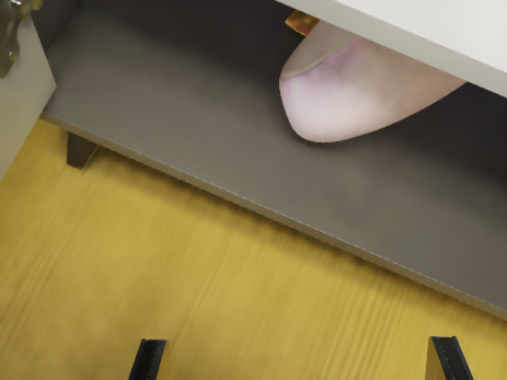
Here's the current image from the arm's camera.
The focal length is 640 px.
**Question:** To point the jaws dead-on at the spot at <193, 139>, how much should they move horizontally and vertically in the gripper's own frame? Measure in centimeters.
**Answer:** It's 7.0 cm left and 2.9 cm down.

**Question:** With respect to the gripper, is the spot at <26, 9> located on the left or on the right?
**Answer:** Left, no doubt.

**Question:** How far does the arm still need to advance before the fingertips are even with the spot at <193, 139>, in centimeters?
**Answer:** 29.3 cm forward.

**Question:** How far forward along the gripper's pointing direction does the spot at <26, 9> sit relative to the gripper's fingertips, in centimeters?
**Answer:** Around 22.5 cm to go.

